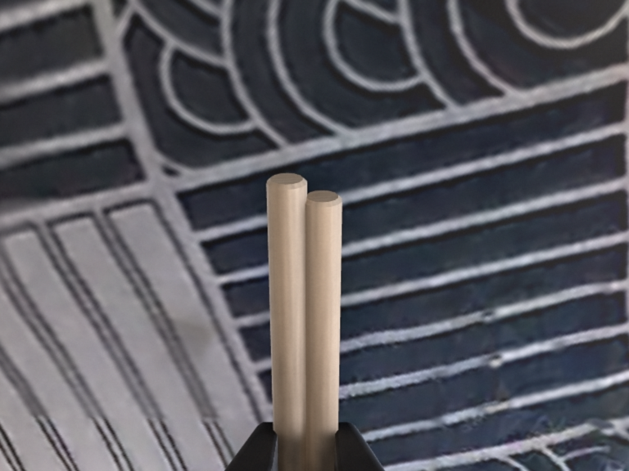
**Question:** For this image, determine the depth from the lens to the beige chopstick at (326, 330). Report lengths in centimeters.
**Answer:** It's roughly 9.6 cm from the lens.

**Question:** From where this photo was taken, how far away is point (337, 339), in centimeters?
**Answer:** Looks like 9.8 cm.

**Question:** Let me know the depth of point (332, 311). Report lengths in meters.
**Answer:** It's 0.095 m away.

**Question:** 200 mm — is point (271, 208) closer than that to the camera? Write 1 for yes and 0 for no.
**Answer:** 1

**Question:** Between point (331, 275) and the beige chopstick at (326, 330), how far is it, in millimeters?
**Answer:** They're about 8 mm apart.

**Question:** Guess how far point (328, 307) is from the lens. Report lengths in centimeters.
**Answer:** 9.5 cm or so.

